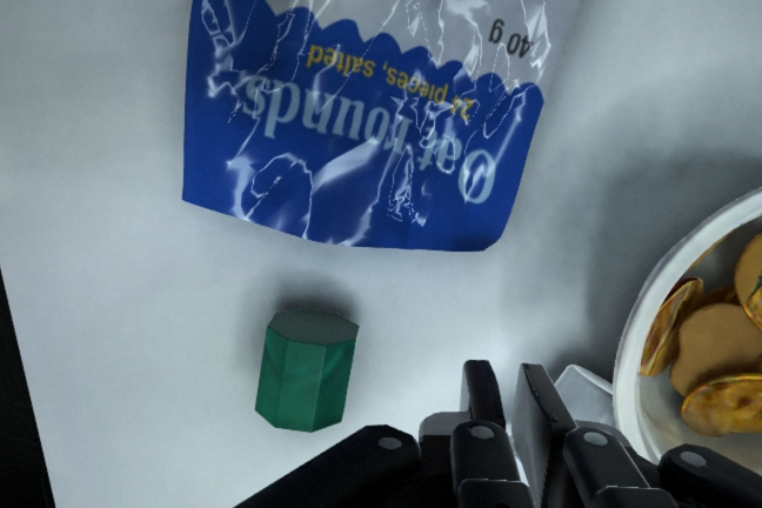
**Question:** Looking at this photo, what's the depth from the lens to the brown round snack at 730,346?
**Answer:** 26.2 centimeters

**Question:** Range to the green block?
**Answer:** 23.7 centimeters

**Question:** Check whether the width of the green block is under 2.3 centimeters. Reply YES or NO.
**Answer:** NO

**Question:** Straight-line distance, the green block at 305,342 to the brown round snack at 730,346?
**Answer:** 18.3 centimeters

